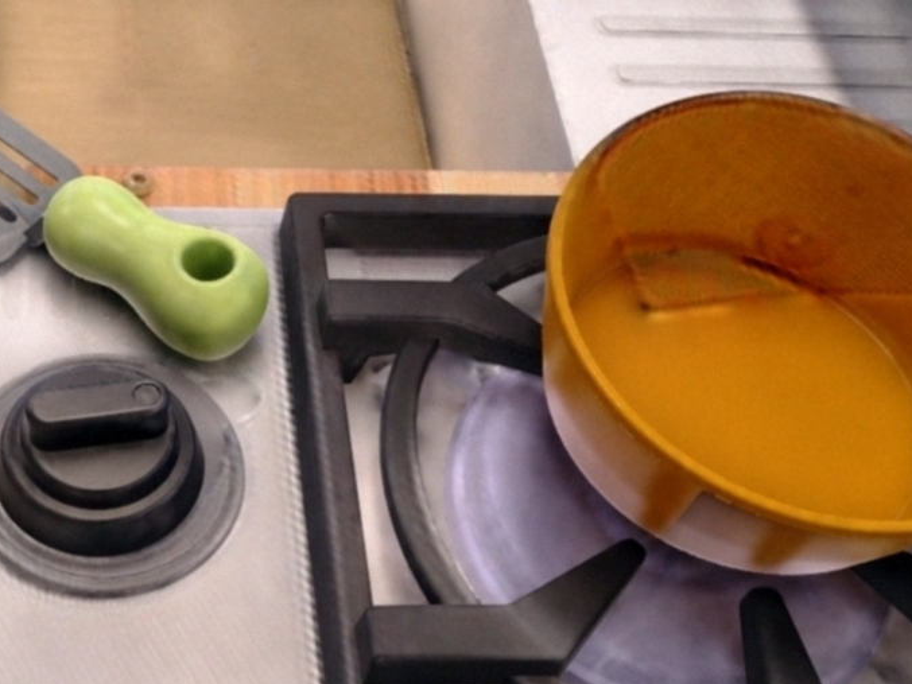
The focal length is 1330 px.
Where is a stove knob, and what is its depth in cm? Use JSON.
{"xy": [140, 451], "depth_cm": 21.9}
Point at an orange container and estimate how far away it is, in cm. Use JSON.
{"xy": [812, 295], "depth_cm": 24.2}
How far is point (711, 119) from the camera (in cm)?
22.3
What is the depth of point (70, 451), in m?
0.217
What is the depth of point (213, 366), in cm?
24.8
